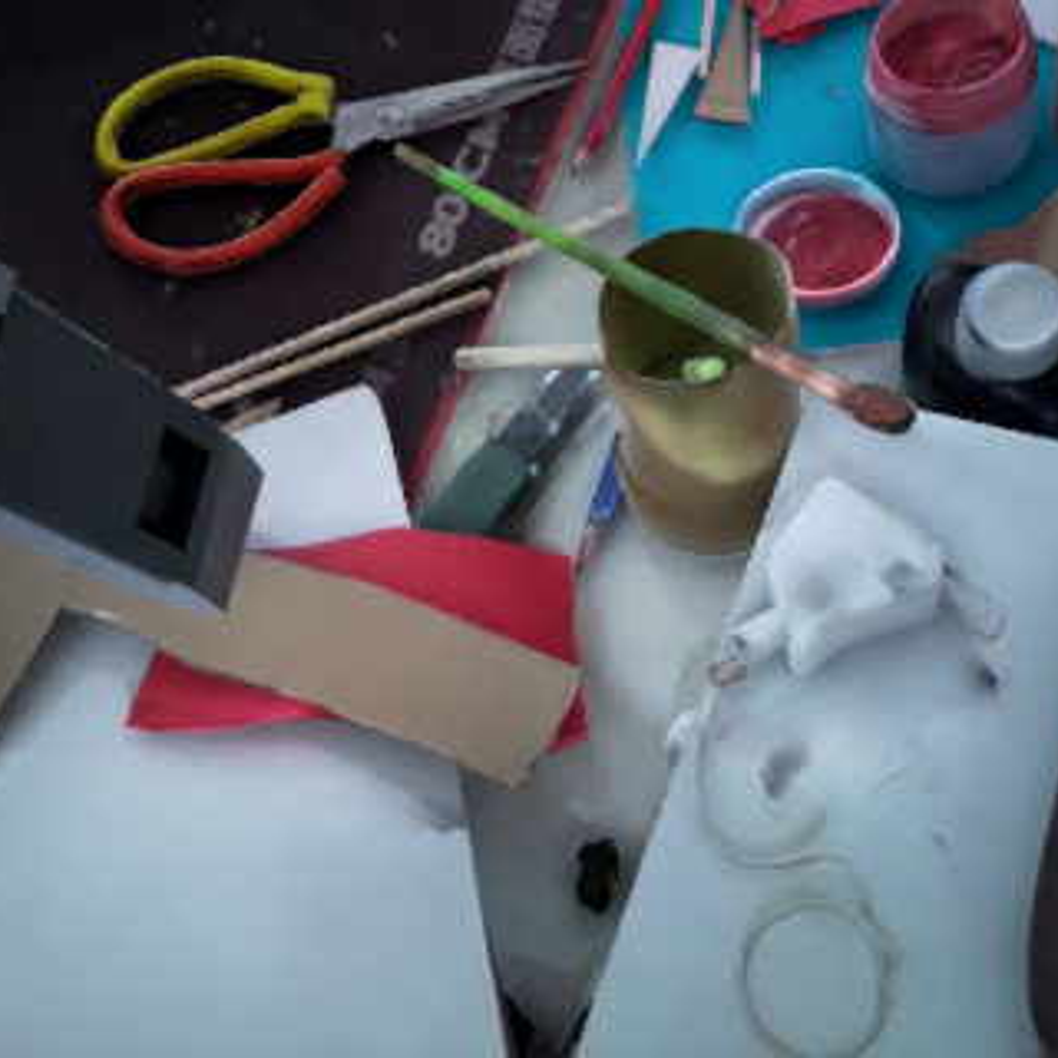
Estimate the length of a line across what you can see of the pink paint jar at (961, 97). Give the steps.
Real size ~ 6.0 cm
Edges: (866, 97), (1034, 97)
Apparent size = 1034 - 866 = 168 px
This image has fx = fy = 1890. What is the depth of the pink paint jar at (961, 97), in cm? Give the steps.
Depth = focal length * real size / apparent size = 1890 * 6.0 / 168 = 67.5 cm
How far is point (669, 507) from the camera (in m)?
0.642
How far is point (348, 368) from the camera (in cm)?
72.9
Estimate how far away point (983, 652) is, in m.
0.539
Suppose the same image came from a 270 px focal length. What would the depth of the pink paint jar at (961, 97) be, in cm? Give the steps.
Depth = focal length * real size / apparent size = 270 * 6.0 / 168 = 9.6 cm
